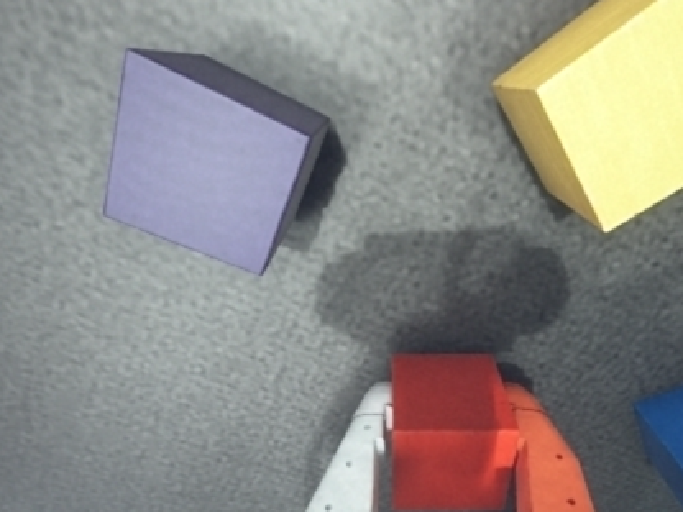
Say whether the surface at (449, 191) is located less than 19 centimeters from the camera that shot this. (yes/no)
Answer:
Yes.
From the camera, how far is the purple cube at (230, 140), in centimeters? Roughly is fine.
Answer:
It's 7 centimeters away.
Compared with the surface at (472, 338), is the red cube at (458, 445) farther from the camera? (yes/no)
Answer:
No.
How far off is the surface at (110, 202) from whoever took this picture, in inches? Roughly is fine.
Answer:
Around 3 inches.
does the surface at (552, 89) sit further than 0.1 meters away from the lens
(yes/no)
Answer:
No.
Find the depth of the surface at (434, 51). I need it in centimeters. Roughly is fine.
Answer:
Depth: 9 centimeters.
